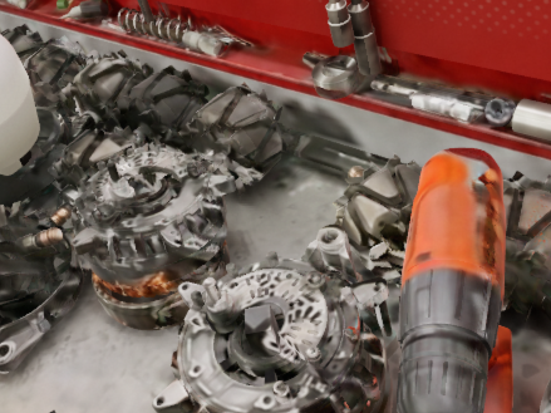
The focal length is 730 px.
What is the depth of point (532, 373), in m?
0.513
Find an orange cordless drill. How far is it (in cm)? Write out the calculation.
Position in the image: (441, 343)
Opposite edges: (399, 300), (502, 300)
Apparent span = 502 - 399 = 103 px
Real span ≈ 4.7 cm
Distance = focal length × real span / apparent span = 730 × 4.7 / 103 = 33.3 cm
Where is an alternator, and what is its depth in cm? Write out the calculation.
Position in the image: (147, 183)
Opposite edges: (72, 208), (226, 233)
Apparent span = √((226 - 72)² + (233 - 208)²) = 156 px
Real span ≈ 13.0 cm
Distance = focal length × real span / apparent span = 730 × 13.0 / 156 = 60.8 cm
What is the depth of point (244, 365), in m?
0.423
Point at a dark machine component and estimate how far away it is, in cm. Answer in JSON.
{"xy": [8, 245], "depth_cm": 63.3}
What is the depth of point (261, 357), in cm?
42.4
